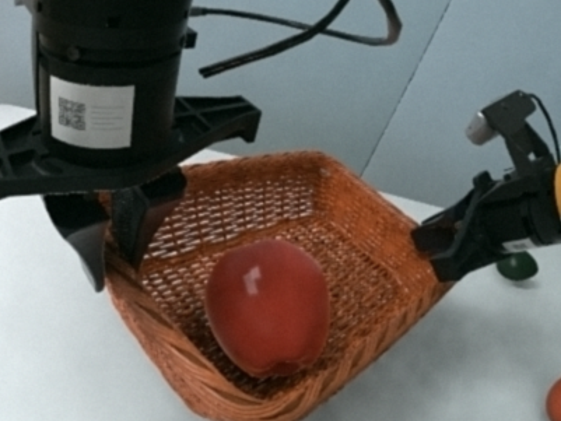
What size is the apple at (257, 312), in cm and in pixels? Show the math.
Real size ≈ 7.3 cm
Edges: (209, 327), (328, 291)
Apparent size = √((328 - 209)² + (327 - 291)²) = 124 px
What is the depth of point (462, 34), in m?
0.671
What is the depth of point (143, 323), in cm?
18.4
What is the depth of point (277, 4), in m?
0.562
